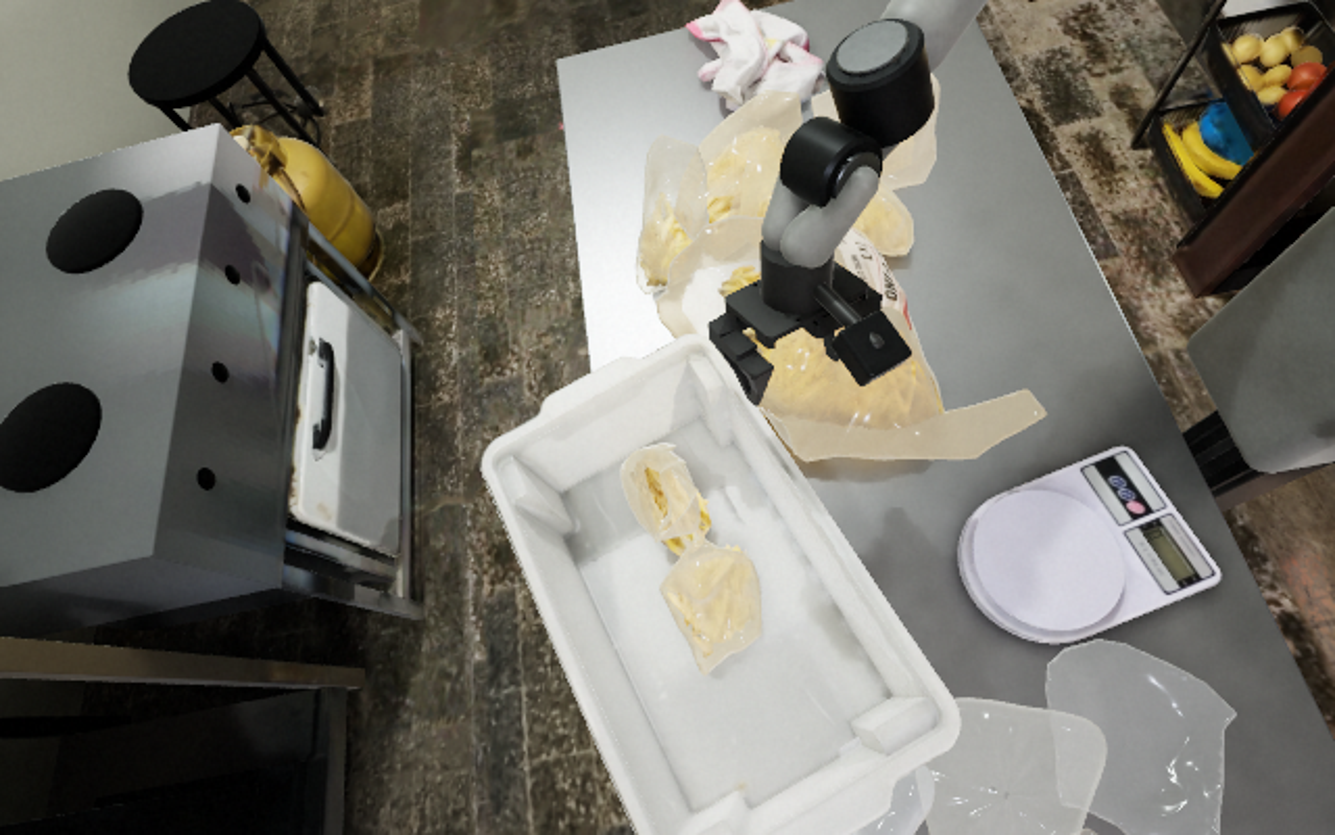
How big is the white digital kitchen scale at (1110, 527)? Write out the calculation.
Physical span ≈ 22.7 cm
Edges: (970, 595), (1176, 511)
Apparent span = √((1176 - 970)² + (595 - 511)²) = 222 px
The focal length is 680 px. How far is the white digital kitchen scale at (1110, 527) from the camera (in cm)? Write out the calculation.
Depth = focal length × physical span / apparent span = 680 × 22.7 / 222 = 69.5 cm
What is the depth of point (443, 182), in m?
2.249
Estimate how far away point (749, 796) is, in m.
0.670
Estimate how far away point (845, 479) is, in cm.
78.1
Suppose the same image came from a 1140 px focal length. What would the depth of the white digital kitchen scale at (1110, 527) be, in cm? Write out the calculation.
Depth = focal length × physical span / apparent span = 1140 × 22.7 / 222 = 116.6 cm
